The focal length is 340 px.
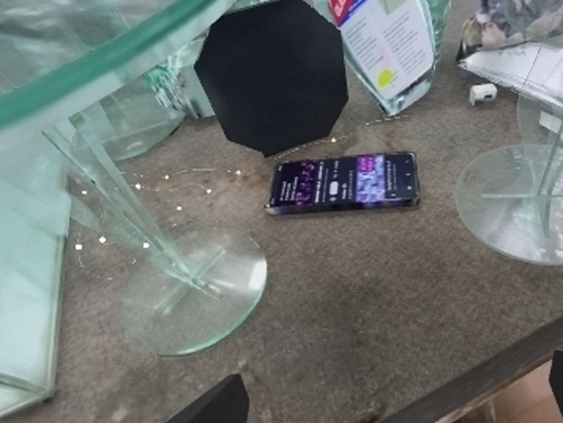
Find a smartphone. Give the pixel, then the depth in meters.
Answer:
(314, 187), 0.358 meters

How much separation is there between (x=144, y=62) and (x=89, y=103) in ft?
0.062

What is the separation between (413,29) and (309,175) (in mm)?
193

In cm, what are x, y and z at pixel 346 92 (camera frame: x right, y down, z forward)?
(8.6, -12.9, 40.3)

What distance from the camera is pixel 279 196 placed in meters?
0.364

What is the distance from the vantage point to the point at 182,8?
0.402 ft

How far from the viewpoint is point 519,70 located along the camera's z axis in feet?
1.170

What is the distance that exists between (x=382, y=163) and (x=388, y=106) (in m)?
0.096

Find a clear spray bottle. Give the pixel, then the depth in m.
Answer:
(388, 68), 0.395 m

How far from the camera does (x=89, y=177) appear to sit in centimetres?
25.8

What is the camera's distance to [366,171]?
0.350 meters

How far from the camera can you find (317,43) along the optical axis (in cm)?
36.4

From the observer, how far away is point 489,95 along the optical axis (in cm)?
37.1

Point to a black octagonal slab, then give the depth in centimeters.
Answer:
(273, 97), 38.5 centimeters

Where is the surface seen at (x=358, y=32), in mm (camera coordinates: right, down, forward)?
(94, -182, 380)

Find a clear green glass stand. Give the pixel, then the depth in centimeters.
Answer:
(559, 93), 21.0 centimeters

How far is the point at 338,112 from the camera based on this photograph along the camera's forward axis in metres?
0.414
